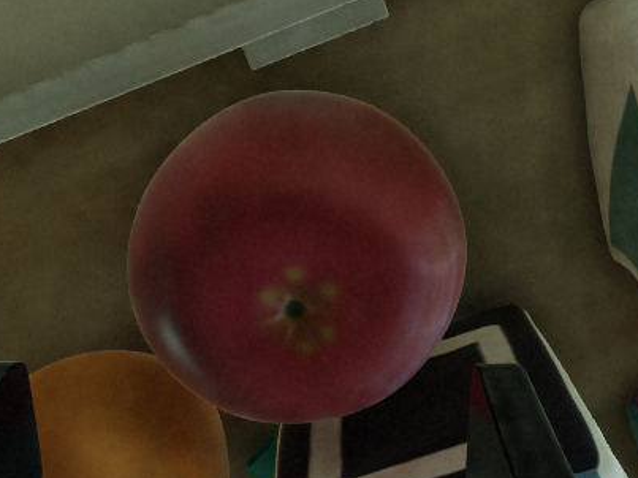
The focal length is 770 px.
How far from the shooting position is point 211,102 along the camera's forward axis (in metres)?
0.213

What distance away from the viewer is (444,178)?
0.169m

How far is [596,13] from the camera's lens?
0.635 ft

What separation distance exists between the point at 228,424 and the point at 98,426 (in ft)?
0.224

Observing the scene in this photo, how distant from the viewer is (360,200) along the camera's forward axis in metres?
0.149

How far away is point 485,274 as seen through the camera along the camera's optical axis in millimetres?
229

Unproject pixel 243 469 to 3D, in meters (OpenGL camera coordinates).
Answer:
(-0.024, -0.074, -0.253)

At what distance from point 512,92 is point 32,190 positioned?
0.139 meters

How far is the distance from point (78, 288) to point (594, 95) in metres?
0.158

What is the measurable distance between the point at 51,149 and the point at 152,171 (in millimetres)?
29

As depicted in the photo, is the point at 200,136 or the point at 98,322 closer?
the point at 200,136

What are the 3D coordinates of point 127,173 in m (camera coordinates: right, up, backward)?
(-0.055, 0.019, -0.221)

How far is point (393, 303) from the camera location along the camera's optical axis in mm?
155

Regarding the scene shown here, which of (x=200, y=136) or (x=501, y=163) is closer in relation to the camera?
(x=200, y=136)

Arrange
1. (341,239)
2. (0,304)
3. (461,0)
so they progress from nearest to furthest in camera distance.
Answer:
1. (341,239)
2. (461,0)
3. (0,304)

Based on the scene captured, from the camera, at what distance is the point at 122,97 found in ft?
0.700

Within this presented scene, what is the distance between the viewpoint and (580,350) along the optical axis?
237 mm
